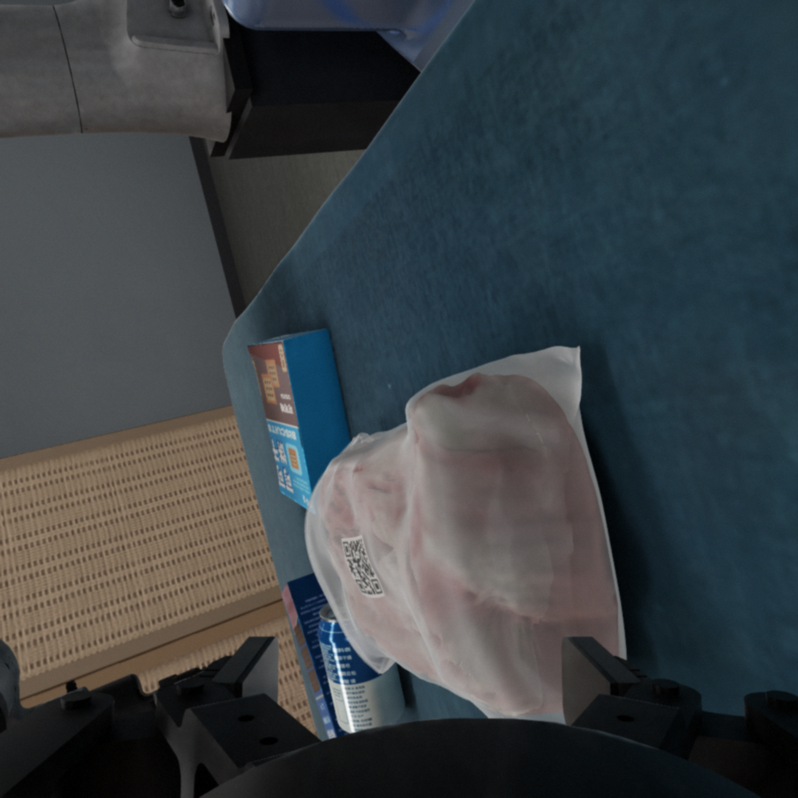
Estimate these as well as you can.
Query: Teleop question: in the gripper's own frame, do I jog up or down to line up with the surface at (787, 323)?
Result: up
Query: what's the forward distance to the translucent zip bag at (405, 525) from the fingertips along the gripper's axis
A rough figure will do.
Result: 0.14 meters
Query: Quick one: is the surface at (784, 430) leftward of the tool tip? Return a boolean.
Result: false
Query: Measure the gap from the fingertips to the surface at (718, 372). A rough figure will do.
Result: 0.14 meters
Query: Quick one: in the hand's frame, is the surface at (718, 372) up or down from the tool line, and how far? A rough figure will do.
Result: 0.08 meters up
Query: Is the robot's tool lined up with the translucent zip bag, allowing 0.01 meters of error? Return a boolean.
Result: false
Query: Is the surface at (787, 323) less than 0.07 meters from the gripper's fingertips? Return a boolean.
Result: false
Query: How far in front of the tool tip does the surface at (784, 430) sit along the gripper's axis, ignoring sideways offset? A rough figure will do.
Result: 0.03 meters
